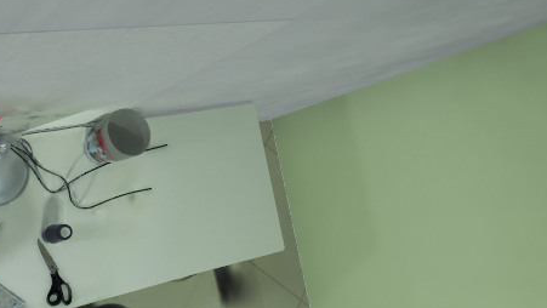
Query: quick q: the grey cylindrical container at (135, 133) under 1 metre from the cam? Yes or no?
Result: No.
Query: what is distance of the surface at (55, 227) to the camera
Answer in meters. Use a full sentence.
Result: In this image, the depth of the surface at (55, 227) is roughly 1.71 metres.
Query: How far is the grey cylindrical container at (135, 133) from the surface at (55, 227) in meters? Use a full sentence.
Result: Going straight from the grey cylindrical container at (135, 133) to the surface at (55, 227) covers 0.39 metres.
Query: What depth does the camera see the surface at (103, 126) at in meters? Use a full sentence.
Result: The camera's distance to the surface at (103, 126) comes out to 1.80 metres.
Query: I want to know how far the surface at (132, 112) is from the camera. Answer in meters. Use a full sentence.
Result: Measured from the camera, the surface at (132, 112) is 1.86 metres away.
Query: How far is the surface at (131, 142) from me, looking through this camera in meters? Use a full sentence.
Result: The scene depth at the surface at (131, 142) is 1.94 metres.
Query: What's the camera's distance to the surface at (53, 237) in meters? Use a full sentence.
Result: The distance between the lens and the surface at (53, 237) is 1.71 metres.
